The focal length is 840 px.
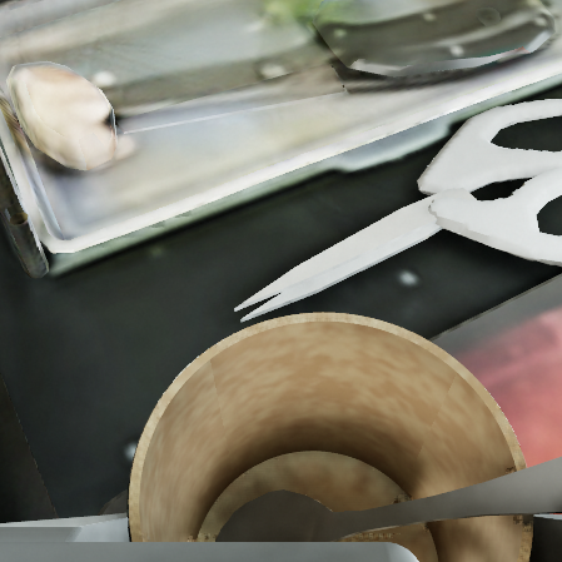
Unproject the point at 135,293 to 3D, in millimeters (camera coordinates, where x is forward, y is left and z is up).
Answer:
(323, 56, -5)

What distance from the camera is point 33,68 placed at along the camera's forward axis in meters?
0.353

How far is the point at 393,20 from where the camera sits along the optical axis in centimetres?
40.2

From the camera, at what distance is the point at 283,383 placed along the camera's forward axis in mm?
202

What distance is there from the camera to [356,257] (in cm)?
32.2

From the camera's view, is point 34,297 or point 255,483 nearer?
point 255,483

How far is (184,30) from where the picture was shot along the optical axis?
0.407 meters

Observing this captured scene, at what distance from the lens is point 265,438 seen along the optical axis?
0.729 feet

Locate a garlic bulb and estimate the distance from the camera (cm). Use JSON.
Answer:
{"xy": [78, 112], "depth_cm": 34.7}

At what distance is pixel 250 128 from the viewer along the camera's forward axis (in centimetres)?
36.9

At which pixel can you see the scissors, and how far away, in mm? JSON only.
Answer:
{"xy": [551, 173], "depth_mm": 338}

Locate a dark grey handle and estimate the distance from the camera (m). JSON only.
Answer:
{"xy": [383, 20], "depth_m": 0.403}

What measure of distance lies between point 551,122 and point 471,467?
0.755ft

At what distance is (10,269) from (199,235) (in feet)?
0.246

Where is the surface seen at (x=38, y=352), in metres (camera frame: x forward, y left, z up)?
(0.309, 0.089, -0.026)

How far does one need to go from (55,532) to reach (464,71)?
317mm

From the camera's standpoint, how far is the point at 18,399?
0.978ft

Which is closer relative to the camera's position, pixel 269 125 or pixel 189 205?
pixel 189 205

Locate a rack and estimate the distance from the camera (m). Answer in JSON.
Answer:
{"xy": [167, 14], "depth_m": 0.415}

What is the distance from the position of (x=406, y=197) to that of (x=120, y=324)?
12.8cm
